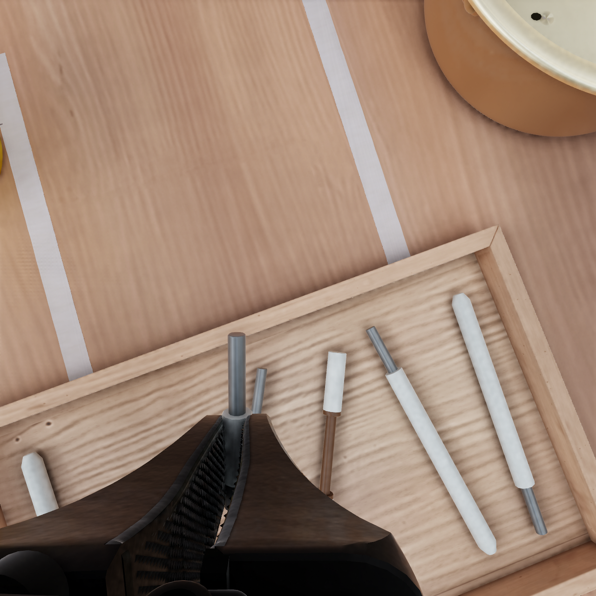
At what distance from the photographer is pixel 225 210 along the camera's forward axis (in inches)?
8.01

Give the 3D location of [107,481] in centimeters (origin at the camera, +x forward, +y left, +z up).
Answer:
(18.4, 8.5, -8.2)

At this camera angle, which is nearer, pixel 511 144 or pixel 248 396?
pixel 248 396

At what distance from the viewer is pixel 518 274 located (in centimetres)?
17.9

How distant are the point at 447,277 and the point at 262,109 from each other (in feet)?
0.405

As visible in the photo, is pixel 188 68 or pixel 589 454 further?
pixel 188 68

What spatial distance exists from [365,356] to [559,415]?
85mm

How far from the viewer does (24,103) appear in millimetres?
204

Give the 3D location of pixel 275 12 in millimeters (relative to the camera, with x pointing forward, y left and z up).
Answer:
(211, 11, 146)

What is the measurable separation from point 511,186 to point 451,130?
0.136 ft

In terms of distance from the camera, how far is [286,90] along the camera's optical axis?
0.683 feet

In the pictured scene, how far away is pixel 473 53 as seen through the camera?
0.175 meters

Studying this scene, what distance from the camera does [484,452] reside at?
18.9 cm

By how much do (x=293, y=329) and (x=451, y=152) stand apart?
12.0cm

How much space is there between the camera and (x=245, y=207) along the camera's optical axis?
204mm

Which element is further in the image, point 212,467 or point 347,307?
point 347,307

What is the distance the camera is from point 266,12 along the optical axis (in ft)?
0.690
